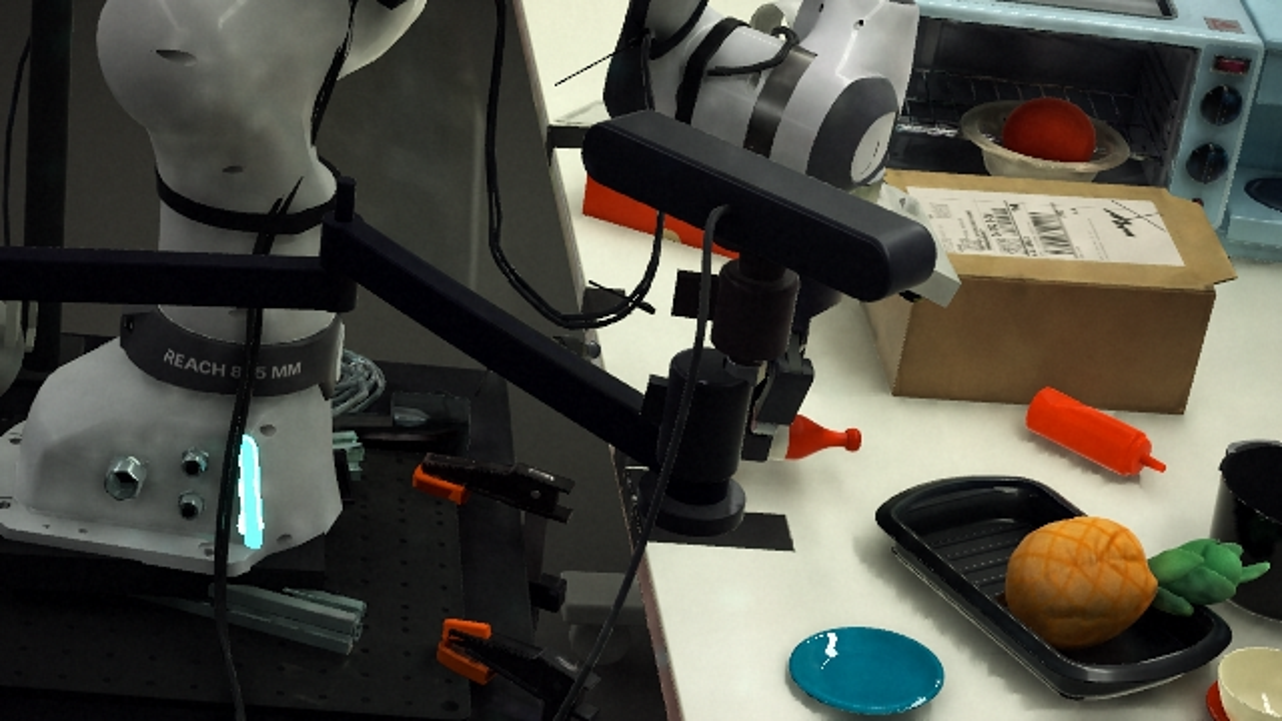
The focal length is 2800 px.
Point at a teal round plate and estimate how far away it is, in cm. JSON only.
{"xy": [826, 675], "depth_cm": 179.4}
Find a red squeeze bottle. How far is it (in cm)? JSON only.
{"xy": [1136, 449], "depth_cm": 206.9}
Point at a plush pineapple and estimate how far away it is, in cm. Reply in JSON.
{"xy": [1082, 581], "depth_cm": 182.7}
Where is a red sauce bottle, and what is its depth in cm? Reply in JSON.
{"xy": [804, 445], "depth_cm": 199.8}
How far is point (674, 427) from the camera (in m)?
1.26
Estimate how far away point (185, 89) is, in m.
1.53
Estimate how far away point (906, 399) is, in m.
2.15
